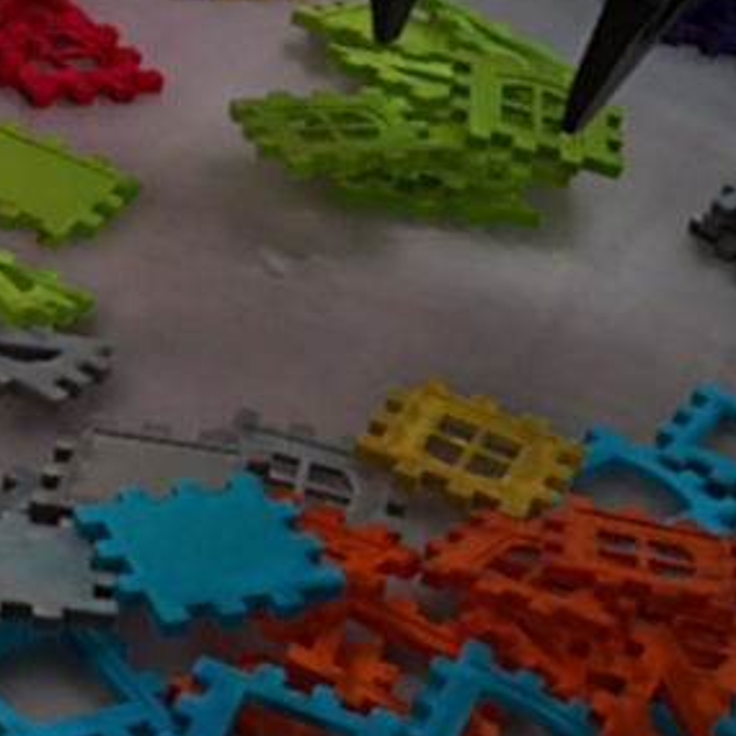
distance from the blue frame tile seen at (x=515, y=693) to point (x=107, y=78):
31.1cm
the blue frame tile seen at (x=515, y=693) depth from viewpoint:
90.3cm
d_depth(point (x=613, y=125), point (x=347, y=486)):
17.7cm
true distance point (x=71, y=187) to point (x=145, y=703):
24.9cm
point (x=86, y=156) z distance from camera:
109.5cm
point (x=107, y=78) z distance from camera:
114.1cm
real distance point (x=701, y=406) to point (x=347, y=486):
13.3cm
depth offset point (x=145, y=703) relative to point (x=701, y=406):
-19.9cm
